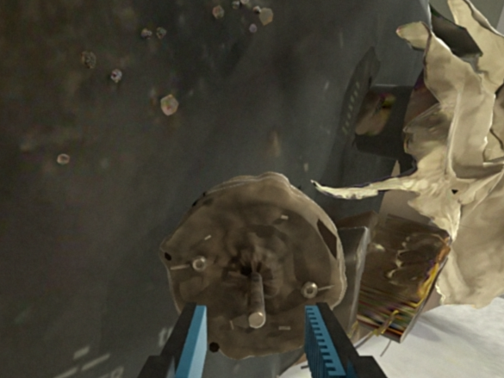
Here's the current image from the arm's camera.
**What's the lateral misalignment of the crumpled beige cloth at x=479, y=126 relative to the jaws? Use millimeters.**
About 177 mm to the right, I think.

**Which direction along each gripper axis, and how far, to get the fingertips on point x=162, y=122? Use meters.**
The hand-frame displacement from the fingertips to point x=162, y=122 is 0.043 m to the left, 0.070 m up and 0.077 m forward.

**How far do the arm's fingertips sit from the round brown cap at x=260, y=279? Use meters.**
About 0.048 m from the round brown cap at x=260, y=279.

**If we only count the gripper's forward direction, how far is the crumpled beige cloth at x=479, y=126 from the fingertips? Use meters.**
About 0.220 m, forward only.

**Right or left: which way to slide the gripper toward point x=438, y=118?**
Right.

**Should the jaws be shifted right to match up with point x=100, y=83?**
nope

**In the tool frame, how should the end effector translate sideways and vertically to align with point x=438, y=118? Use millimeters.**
To line the gripper up with point x=438, y=118 in its own frame, it should move 137 mm to the right and 77 mm up.

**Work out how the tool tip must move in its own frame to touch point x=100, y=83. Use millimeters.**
The TCP reaches point x=100, y=83 after a tool-frame translation of 62 mm to the left, 84 mm up and 45 mm forward.

